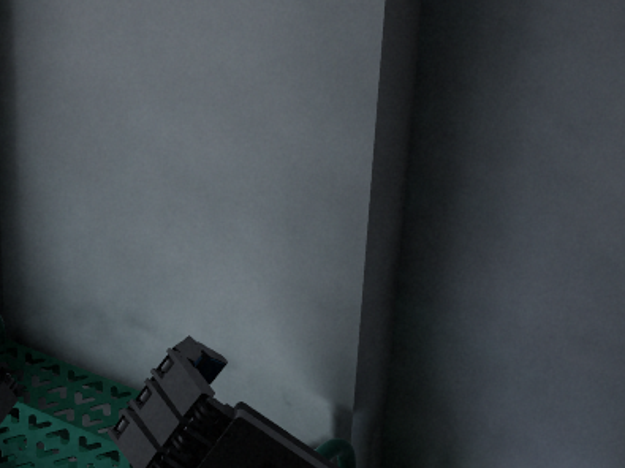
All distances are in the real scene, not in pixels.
range the point at (211, 459) to the point at (94, 388): 1.05 meters.
range the point at (62, 429) to the point at (223, 435): 0.66 meters.
range the point at (165, 429) to the point at (196, 413): 0.03 meters.
the point at (94, 388) depth: 2.91 meters.
the point at (211, 459) camera depth: 1.88 meters.
camera depth of the point at (196, 413): 1.88 meters.
